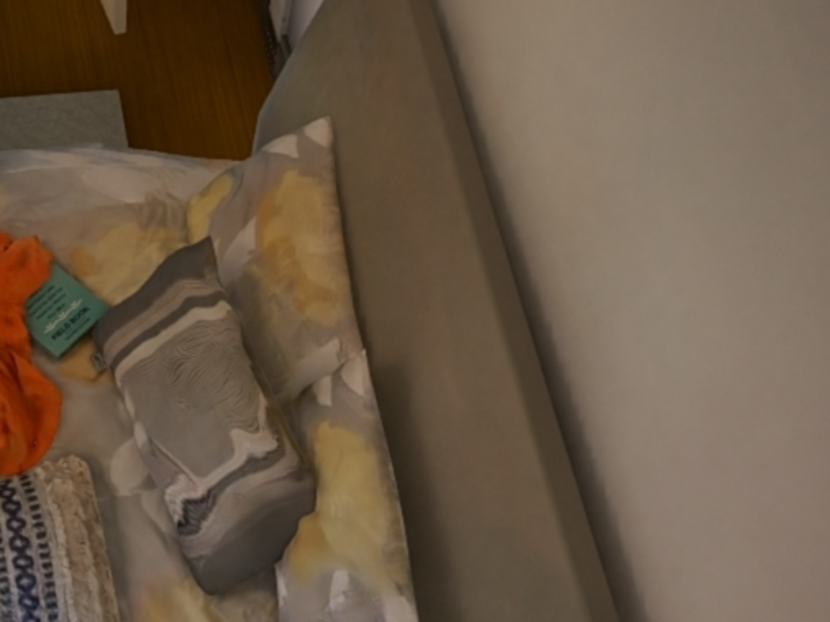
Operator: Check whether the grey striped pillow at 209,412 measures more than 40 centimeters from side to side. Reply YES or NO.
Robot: NO.
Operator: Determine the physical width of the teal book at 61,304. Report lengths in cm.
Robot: Around 15 centimeters.
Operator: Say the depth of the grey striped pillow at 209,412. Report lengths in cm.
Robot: Around 279 centimeters.
